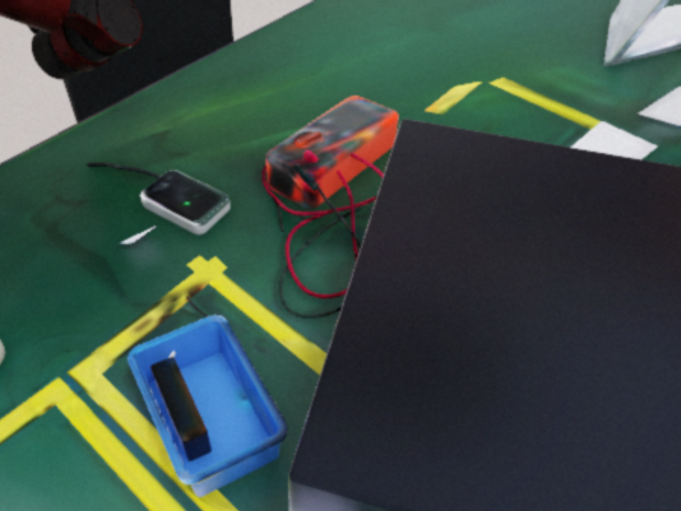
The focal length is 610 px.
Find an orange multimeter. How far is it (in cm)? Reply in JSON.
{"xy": [316, 147], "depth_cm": 76.7}
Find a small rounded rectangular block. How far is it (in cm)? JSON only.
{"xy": [170, 196], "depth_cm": 76.1}
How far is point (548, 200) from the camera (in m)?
0.52
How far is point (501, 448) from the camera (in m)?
0.38
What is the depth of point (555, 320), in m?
0.44
